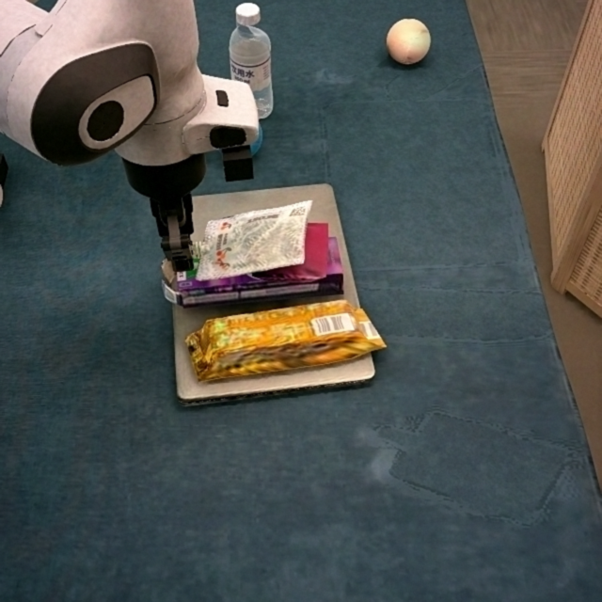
Can you tell if the point at column 523, row 116 is more than 100 cm away from the camera? (yes/no)
Answer: Yes
Can you tell if the point at column 316, row 356 is more than 60 cm away from the camera? (yes/no)
Answer: Yes
Can you tell if the white spouted pouch at column 276, row 231 is more than 100 cm away from the camera? (yes/no)
Answer: No
Can you tell if the point at column 594, row 286 is more than 80 cm away from the camera? (yes/no)
Answer: Yes
Can you tell if the point at column 87, row 157 is more than 100 cm away from the camera? (yes/no)
Answer: No
Can you tell if the golden yellow snack package at column 284, row 330 is more than 50 cm away from the camera? (yes/no)
Answer: Yes
